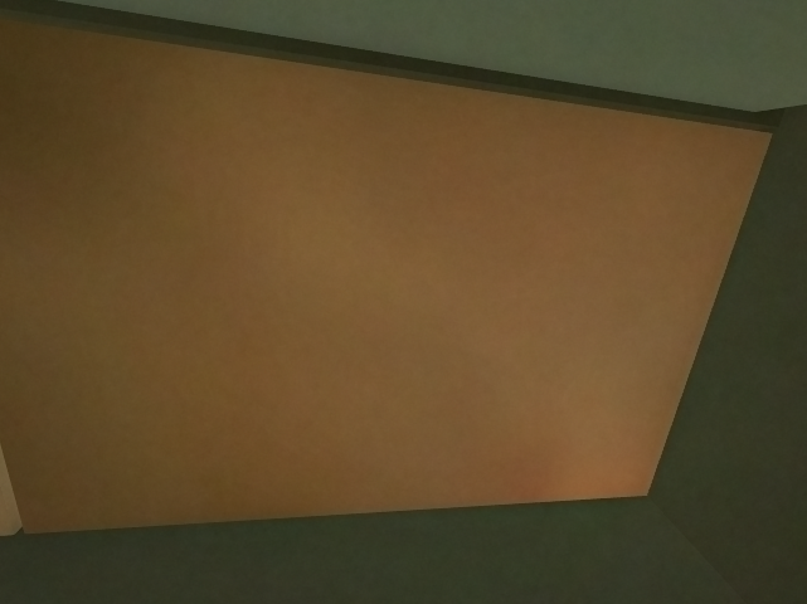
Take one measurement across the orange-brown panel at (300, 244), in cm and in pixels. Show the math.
Physical size ≈ 27.7 cm
Edge pixels: (259, 519), (327, 66)
Size in pixels = √((327 − 259)² + (519 − 66)²) = 458 px
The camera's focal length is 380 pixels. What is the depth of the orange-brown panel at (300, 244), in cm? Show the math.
Distance = focal length × physical size / size in pixels = 380 × 27.7 / 458 = 23.0 cm
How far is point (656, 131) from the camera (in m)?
0.219
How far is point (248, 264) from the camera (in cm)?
20.5
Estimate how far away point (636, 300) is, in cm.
25.2
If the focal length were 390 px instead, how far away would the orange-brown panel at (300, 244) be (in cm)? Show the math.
Distance = focal length × physical size / size in pixels = 390 × 27.7 / 458 = 23.6 cm
